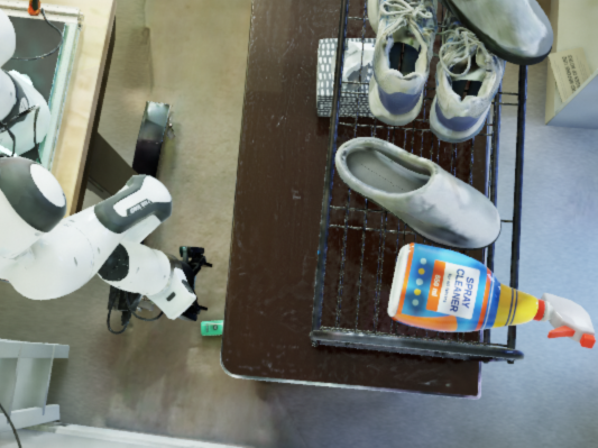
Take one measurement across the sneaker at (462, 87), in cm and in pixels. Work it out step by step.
Physical span ≈ 16.2 cm
Endpoints: (452, 142), (473, 33)
Apparent span = √((473 - 452)² + (142 - 33)²) = 111 px
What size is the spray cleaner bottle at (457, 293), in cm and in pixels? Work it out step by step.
Physical span ≈ 20.4 cm
Endpoints: (392, 280), (537, 309)
Apparent span = √((537 - 392)² + (309 - 280)²) = 148 px
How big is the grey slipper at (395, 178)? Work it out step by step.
Physical span ≈ 26.5 cm
Endpoints: (341, 144), (494, 242)
Apparent span = √((494 - 341)² + (242 - 144)²) = 182 px
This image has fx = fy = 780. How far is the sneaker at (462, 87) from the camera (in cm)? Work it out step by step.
Depth = focal length × physical span / apparent span = 780 × 16.2 / 111 = 113.8 cm
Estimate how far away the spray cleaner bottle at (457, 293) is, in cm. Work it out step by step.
Depth = focal length × physical span / apparent span = 780 × 20.4 / 148 = 107.5 cm
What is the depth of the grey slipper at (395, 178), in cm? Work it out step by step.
Depth = focal length × physical span / apparent span = 780 × 26.5 / 182 = 113.6 cm
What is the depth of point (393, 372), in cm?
145.1
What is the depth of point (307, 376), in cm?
146.5
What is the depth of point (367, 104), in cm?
146.8
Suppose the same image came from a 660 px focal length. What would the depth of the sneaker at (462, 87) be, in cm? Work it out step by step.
Depth = focal length × physical span / apparent span = 660 × 16.2 / 111 = 96.3 cm
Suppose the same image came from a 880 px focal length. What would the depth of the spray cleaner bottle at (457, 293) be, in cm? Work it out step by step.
Depth = focal length × physical span / apparent span = 880 × 20.4 / 148 = 121.3 cm
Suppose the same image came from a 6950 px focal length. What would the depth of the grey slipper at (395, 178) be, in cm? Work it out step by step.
Depth = focal length × physical span / apparent span = 6950 × 26.5 / 182 = 1012.0 cm
